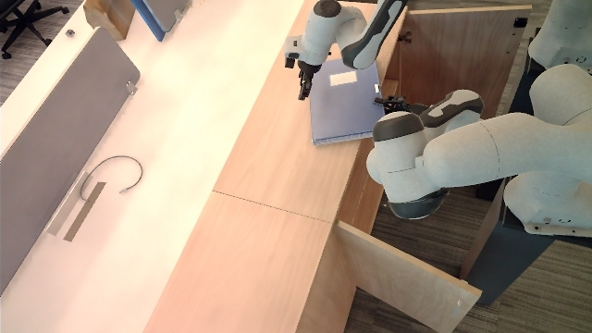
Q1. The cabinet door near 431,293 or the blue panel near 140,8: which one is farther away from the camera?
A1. blue panel

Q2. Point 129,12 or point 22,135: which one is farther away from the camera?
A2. point 129,12

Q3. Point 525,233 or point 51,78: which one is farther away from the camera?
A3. point 51,78

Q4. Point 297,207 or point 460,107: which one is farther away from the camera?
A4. point 297,207

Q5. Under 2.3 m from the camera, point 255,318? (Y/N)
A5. Y

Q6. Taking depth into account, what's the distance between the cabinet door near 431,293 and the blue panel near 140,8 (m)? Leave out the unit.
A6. 1.7

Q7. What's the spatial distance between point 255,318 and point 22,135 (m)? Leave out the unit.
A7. 1.0

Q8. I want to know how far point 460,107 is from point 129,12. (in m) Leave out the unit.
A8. 1.8

